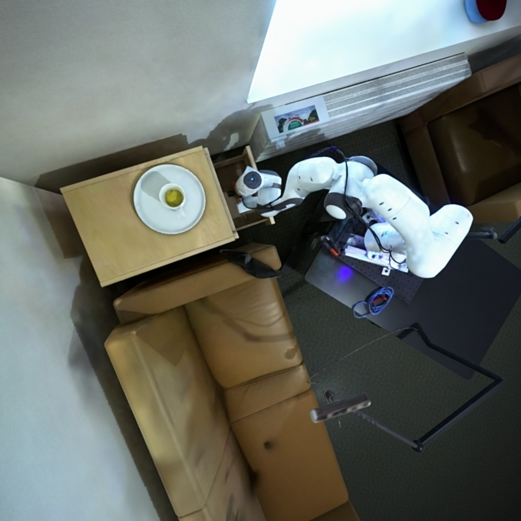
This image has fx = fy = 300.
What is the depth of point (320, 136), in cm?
169.0
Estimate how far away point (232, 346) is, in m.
1.56
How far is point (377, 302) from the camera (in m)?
1.38
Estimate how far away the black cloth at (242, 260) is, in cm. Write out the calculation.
Real size ≈ 24.1 cm
Endpoints: (224, 249), (272, 278)
Size in the image = √((272 − 224)² + (278 − 249)²) = 56 px
Distance = focal length × real size / size in the image = 300 × 24.1 / 56 = 129.1 cm
